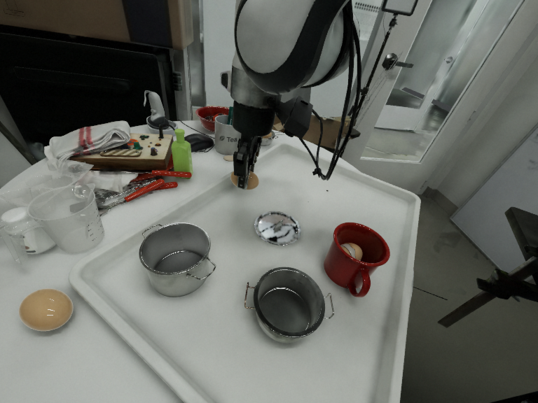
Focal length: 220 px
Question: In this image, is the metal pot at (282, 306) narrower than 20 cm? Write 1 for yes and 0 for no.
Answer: 1

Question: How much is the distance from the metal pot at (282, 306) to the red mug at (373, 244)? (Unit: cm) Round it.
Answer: 19

